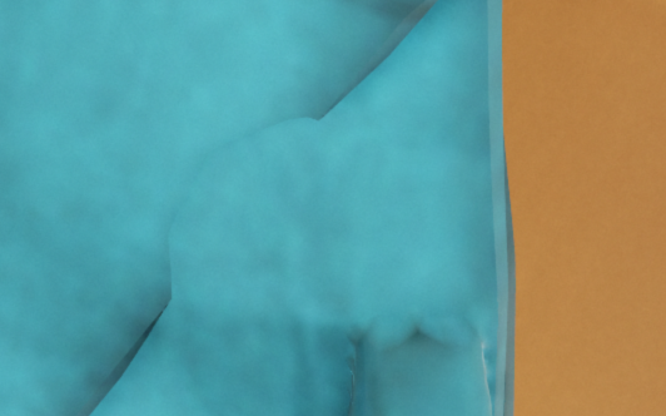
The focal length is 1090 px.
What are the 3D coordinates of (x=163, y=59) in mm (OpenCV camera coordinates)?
(-14, -12, 91)

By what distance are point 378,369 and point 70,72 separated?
36 mm

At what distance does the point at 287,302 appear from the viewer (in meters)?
0.09

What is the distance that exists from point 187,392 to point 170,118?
28 mm

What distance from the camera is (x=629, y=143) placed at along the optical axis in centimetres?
32.6

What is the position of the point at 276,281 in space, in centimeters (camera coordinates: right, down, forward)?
(-0.5, 0.6, 9.3)

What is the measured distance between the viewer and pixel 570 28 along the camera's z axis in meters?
0.34

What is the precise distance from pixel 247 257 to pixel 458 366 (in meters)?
0.02

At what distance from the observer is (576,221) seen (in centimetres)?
33.1

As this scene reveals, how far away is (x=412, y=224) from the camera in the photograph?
0.294 ft

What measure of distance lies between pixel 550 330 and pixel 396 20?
0.26 metres

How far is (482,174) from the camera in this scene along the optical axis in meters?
0.09

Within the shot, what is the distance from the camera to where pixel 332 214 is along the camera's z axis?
90mm

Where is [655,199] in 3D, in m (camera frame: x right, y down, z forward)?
(0.096, -0.002, 0.318)

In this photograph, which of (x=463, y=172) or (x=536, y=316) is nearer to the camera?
(x=463, y=172)

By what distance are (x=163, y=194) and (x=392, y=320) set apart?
0.02 meters

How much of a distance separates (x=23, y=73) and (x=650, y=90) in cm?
26.2

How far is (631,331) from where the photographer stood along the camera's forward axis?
31.6 centimetres

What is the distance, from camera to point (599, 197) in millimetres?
328
